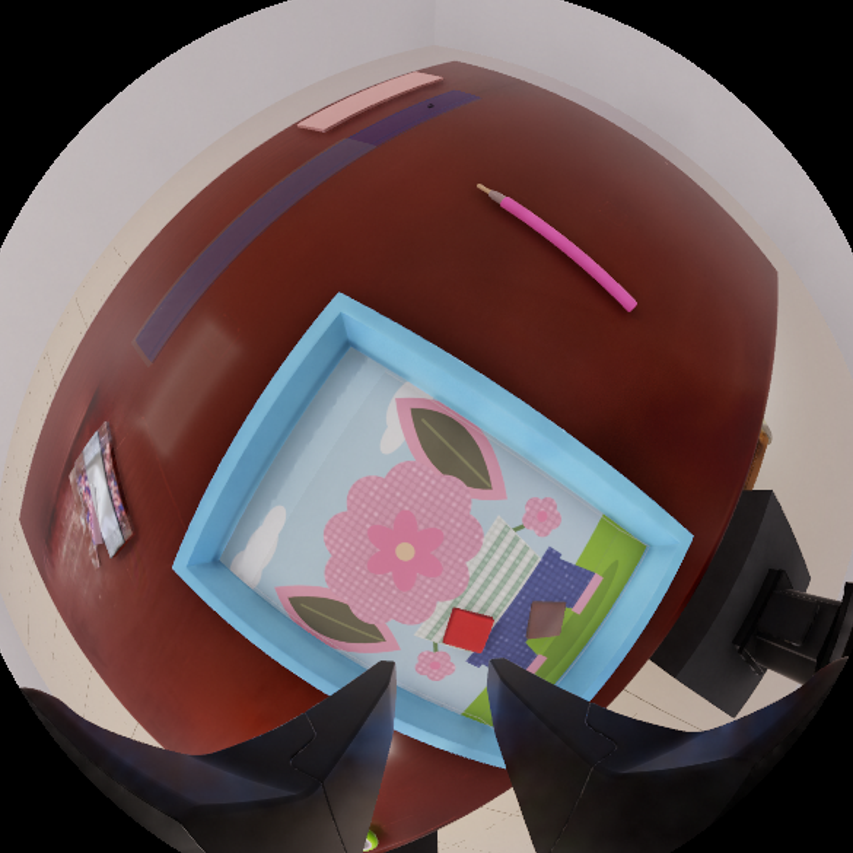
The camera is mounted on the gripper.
TCP correction for the pink pen (cm; positive means right and down)	[+7.1, -16.7]
TCP correction for the pink card (cm; use signs: + is right and down)	[-7.8, -31.4]
TCP correction for the silver striped bead packet at column 107, row 511 (cm; positive means right and down)	[-18.5, -3.1]
TCP correction for the spot at pixel column 88, row 471 (cm; use signs: + is right and down)	[-21.0, -5.2]
TCP correction for the clear purple ruler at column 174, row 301 (cm; positive means right and down)	[-14.8, -15.1]
TCP correction for the spot at pixel column 276, row 528 (cm; count right and down as positive)	[-6.5, -3.3]
tool tip to the red square block at column 473, row 633 (cm)	4.6
